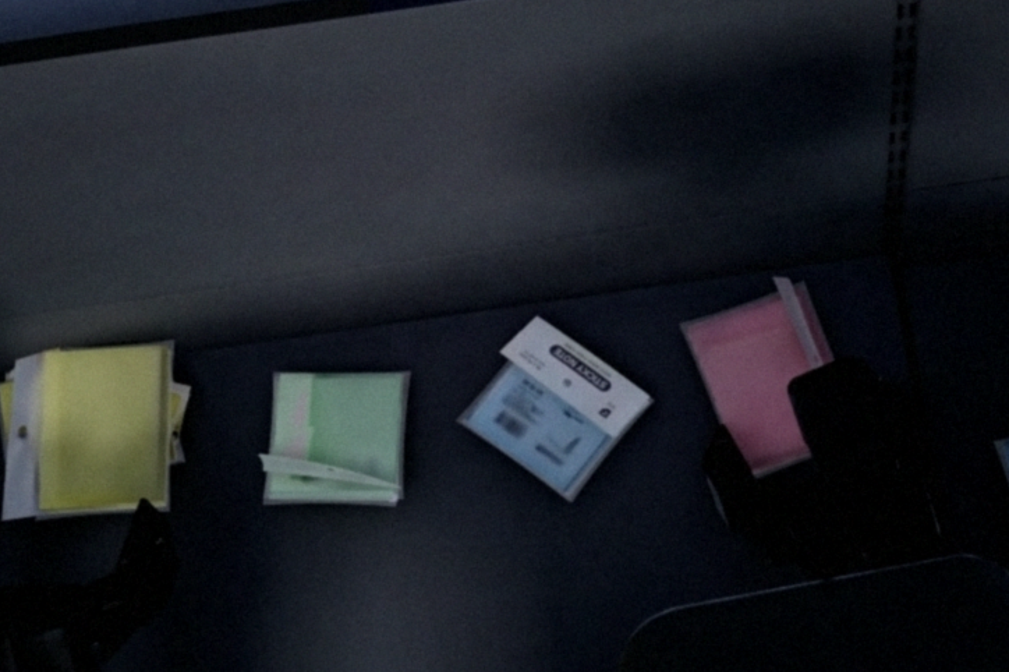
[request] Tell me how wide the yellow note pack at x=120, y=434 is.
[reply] Around 0.3 ft across.
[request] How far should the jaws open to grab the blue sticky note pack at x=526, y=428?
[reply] Something like 0.3 ft.
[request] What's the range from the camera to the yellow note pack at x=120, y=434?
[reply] Looks like 5.2 ft.
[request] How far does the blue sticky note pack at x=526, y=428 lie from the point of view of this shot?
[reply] Estimated at 5.2 ft.
